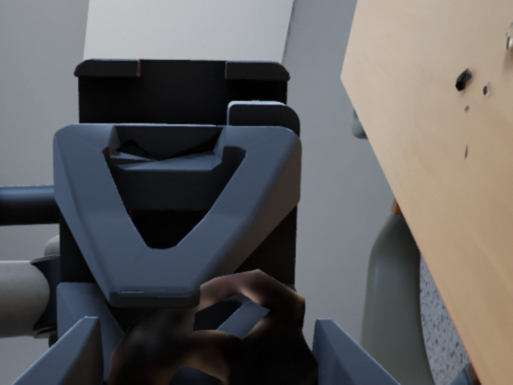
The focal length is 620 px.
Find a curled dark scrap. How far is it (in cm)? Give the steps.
Position in the image: (170, 348)
Endpoints: (128, 327), (303, 327)
Apparent span = 303 − 128 = 175 px
Physical span ≈ 3.0 cm
Depth = focal length × physical span ÷ apparent span = 620 × 3.0 ÷ 175 = 10.6 cm
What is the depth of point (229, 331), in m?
0.143
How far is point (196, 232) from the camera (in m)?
0.124
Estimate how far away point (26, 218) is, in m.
0.213
